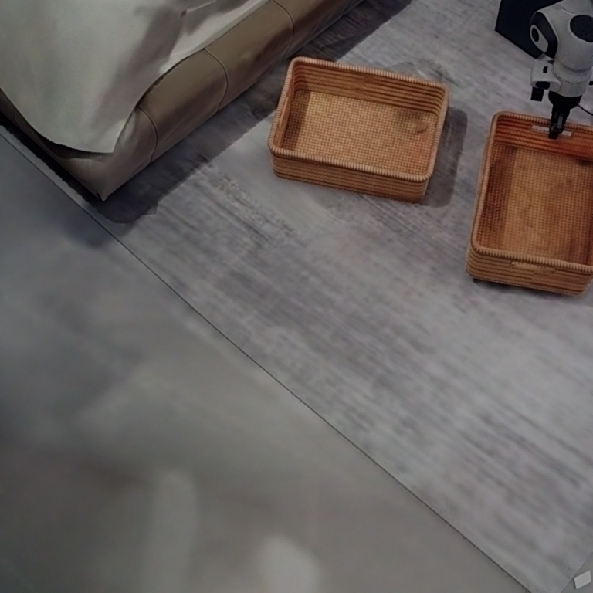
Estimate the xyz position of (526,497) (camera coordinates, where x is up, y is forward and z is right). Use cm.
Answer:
(-42.7, 264.1, 48.9)

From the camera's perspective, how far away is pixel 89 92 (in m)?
2.746

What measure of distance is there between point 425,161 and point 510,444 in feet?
2.500

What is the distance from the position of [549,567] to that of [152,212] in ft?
4.036

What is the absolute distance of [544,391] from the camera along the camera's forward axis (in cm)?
276.4

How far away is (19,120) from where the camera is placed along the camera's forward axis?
2.868m

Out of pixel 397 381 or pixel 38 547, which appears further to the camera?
pixel 397 381

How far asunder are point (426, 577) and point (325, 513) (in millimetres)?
247

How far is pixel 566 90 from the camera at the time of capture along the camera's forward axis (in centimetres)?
278.2

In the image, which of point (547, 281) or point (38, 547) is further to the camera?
point (547, 281)

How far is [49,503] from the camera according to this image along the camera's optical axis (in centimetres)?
263.5

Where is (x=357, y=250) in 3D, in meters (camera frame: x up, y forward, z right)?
(0.109, 2.944, 0.143)

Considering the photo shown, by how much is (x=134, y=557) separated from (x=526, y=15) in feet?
5.433

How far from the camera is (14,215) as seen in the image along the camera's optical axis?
2996 millimetres

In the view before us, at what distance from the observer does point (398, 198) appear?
2.999 m

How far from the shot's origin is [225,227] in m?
2.974

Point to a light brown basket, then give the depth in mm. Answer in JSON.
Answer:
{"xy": [405, 117], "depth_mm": 3132}

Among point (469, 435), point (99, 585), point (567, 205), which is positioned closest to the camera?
point (99, 585)
